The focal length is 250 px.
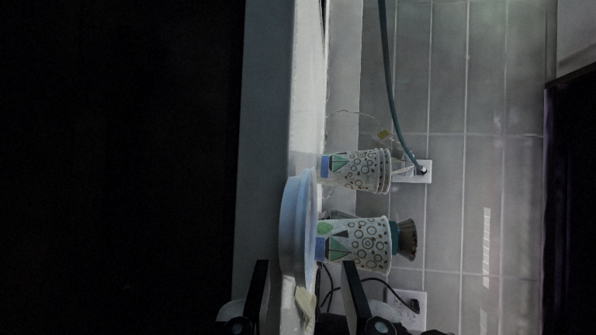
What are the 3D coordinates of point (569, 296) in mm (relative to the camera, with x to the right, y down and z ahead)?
(694, 330, 629)

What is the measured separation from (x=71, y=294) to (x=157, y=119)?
0.539ft

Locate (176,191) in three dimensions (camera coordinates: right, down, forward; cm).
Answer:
(-9.6, 1.9, 19.4)

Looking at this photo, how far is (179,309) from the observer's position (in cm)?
19.1

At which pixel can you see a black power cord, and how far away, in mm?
(319, 311), 575 mm

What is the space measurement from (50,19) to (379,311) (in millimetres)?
344

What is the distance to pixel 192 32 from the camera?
0.646 ft

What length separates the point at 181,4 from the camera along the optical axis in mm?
199

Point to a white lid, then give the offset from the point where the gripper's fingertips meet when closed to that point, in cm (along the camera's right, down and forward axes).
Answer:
[296,253], offset (-0.5, -0.8, 0.7)

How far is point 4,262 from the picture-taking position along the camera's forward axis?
0.22m

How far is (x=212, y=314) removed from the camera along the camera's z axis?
186 millimetres

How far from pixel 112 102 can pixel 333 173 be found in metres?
0.35

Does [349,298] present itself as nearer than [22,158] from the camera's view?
Yes

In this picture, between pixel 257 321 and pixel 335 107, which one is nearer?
pixel 257 321

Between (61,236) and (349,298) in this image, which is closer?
(349,298)

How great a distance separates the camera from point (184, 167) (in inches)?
7.64

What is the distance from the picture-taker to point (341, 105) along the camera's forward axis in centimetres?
76.0

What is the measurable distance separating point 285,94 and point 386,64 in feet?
0.82

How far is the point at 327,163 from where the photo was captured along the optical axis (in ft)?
1.52
